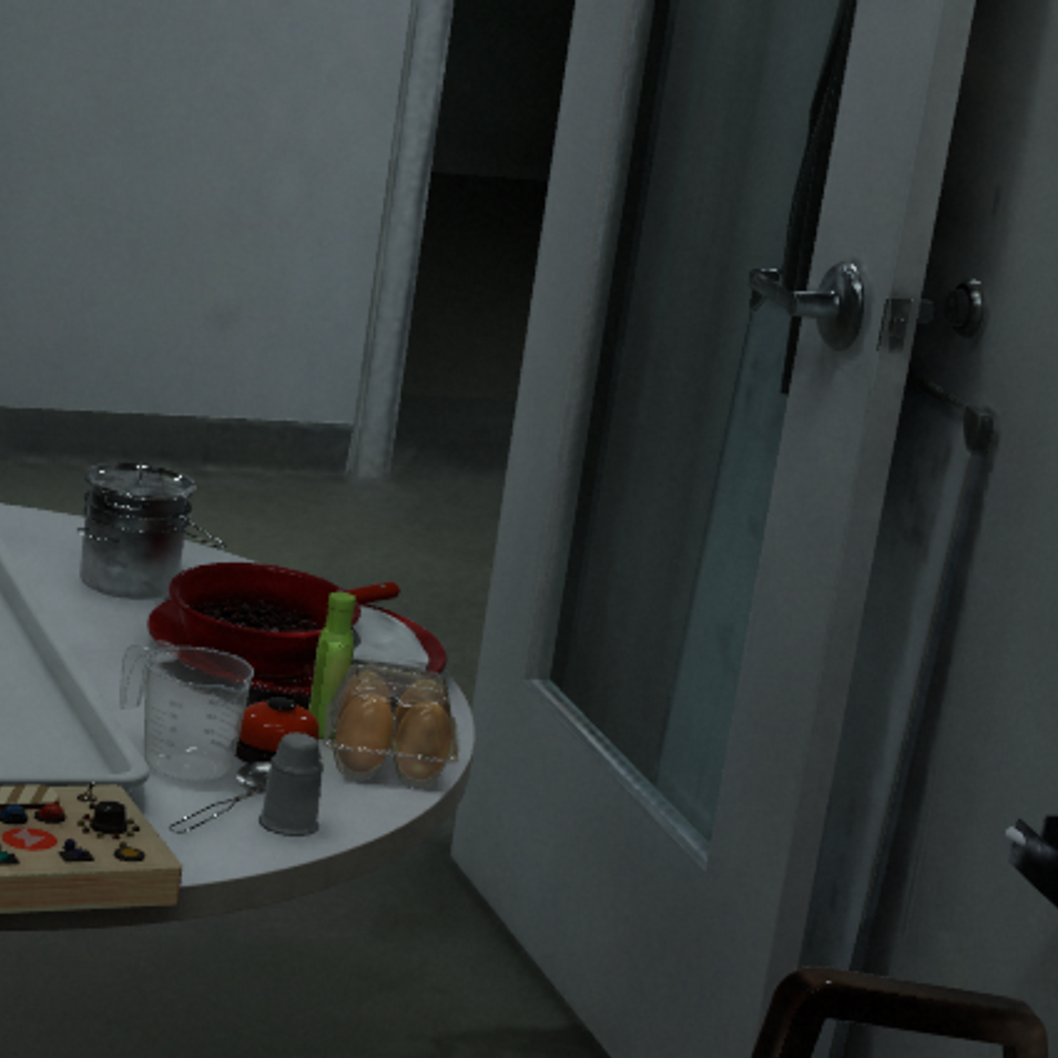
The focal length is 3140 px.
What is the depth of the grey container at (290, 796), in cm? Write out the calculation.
True span ≈ 7.7 cm
Opposite edges: (287, 836), (296, 732)
Apparent span = √((296 - 287)² + (836 - 732)²) = 104 px
Distance from the camera = focal length × true span / apparent span = 3140 × 7.7 / 104 = 232.5 cm
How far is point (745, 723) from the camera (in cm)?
339.0
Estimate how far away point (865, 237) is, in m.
3.172
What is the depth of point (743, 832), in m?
3.390
